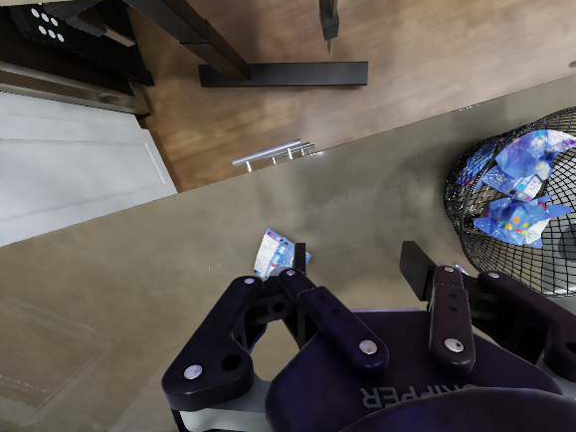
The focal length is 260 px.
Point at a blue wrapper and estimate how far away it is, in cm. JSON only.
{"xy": [543, 145], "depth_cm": 27.1}
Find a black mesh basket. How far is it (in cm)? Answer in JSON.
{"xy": [461, 220], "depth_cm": 24.3}
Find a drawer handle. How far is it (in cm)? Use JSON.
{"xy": [244, 159], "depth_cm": 44.5}
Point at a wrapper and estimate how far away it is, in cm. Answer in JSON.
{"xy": [518, 220], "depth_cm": 29.9}
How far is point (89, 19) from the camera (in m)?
0.380
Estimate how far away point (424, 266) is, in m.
0.136
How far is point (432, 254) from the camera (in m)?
0.374
